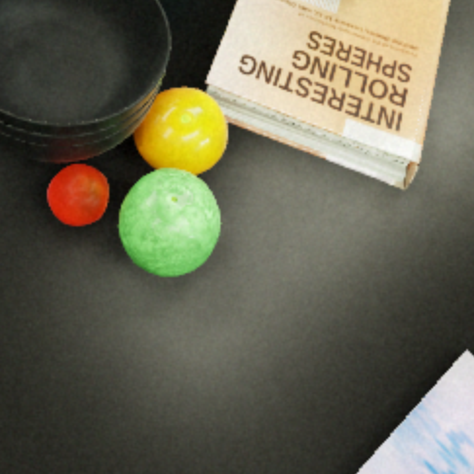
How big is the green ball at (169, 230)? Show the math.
Real size ≈ 7.8 cm
Edges: (169, 168), (169, 276)
Size in the image = 276 − 168 = 108 px
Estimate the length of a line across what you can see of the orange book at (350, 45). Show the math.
Real size ≈ 18.4 cm
Edges: (237, 2), (434, 77)
Size in the image = √((434 − 237)² + (77 − 2)²) = 211 px
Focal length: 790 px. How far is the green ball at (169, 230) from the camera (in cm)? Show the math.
Depth = focal length × real size / size in the image = 790 × 7.8 / 108 = 57.1 cm
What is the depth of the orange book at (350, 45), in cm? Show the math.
Depth = focal length × real size / size in the image = 790 × 18.4 / 211 = 68.9 cm
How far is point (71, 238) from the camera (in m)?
0.613
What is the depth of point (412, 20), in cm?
72.4
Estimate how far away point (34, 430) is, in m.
0.538
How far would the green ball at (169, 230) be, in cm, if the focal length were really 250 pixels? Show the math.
Depth = focal length × real size / size in the image = 250 × 7.8 / 108 = 18.1 cm
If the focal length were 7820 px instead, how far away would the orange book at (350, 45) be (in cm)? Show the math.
Depth = focal length × real size / size in the image = 7820 × 18.4 / 211 = 681.9 cm
